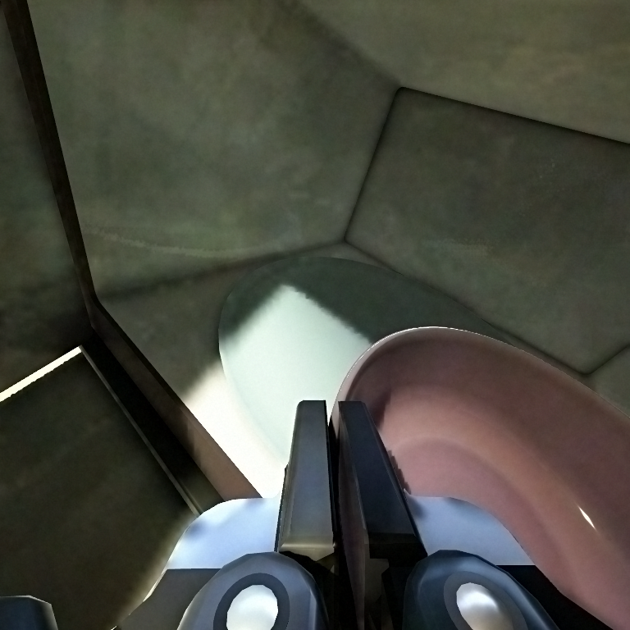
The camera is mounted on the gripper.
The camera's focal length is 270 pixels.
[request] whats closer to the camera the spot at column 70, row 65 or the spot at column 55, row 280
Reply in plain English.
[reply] The spot at column 70, row 65 is closest.
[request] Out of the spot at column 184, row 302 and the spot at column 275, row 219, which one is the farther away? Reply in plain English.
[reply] The spot at column 275, row 219.
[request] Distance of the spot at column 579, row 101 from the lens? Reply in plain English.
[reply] 7 in or so.
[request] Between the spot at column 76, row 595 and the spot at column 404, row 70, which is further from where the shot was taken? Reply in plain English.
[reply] It's the spot at column 404, row 70.
